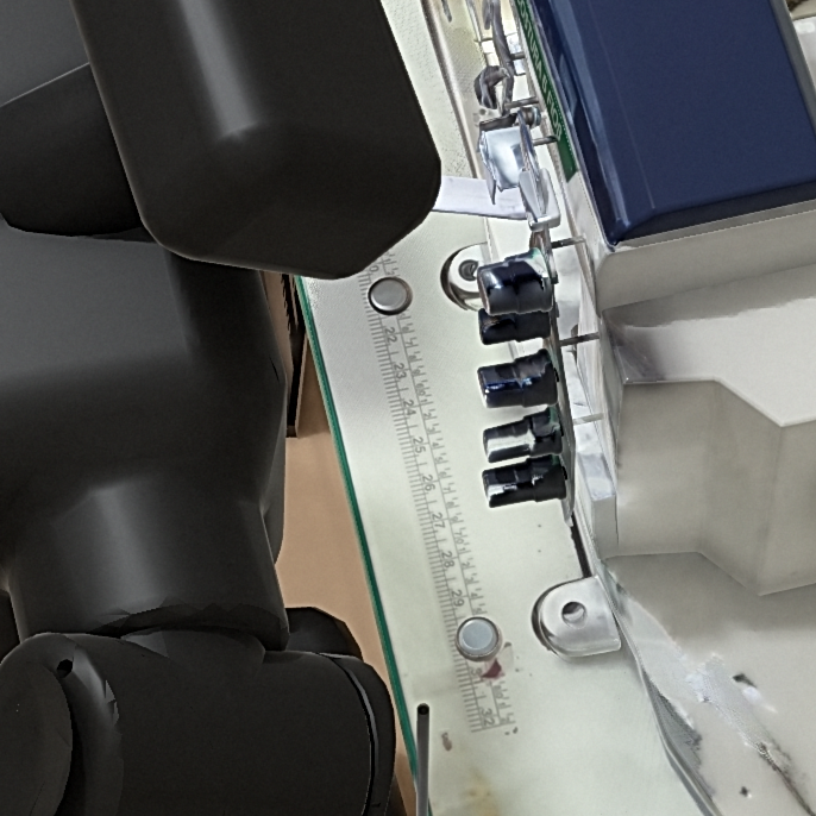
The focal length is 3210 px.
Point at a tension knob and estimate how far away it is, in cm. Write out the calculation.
Pixel: (520, 482)
Edges: (482, 485), (567, 476)
Apparent span = √((567 − 482)² + (485 − 476)²) = 85 px
Physical span ≈ 4.6 cm
Distance = focal length × physical span / apparent span = 3210 × 4.6 / 85 = 173.7 cm
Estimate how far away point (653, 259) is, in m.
1.644
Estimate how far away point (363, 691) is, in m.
1.213
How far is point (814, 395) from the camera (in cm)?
165.2
